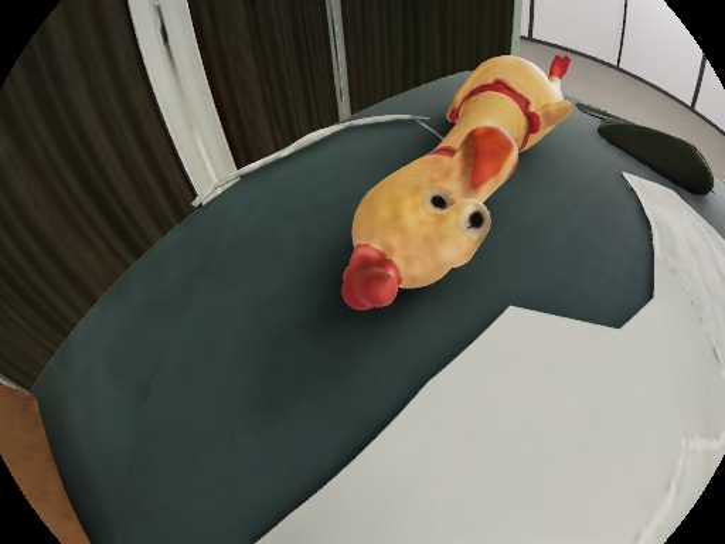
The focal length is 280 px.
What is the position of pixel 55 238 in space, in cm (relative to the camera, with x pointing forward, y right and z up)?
(19.5, -38.4, 4.2)

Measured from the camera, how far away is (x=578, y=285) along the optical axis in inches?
3.61

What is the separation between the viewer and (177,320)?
9.7cm

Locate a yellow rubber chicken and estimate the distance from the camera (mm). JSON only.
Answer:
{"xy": [511, 108], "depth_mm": 118}

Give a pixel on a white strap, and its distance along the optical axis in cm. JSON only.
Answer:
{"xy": [231, 177], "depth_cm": 16.1}

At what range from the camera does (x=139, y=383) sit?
3.09 inches

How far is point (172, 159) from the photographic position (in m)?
0.312

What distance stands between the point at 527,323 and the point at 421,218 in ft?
0.167

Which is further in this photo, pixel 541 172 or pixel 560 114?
pixel 541 172

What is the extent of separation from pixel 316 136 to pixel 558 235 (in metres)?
0.169

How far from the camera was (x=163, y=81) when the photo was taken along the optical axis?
9.28 inches

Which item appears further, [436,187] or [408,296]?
[408,296]

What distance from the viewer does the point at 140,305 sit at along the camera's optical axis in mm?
104

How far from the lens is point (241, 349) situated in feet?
0.288

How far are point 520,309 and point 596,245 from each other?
71 mm

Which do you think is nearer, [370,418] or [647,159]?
[370,418]

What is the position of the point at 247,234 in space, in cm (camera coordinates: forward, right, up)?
(12.8, -5.6, 1.8)

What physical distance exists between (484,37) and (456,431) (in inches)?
34.74

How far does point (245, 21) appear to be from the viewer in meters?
0.299
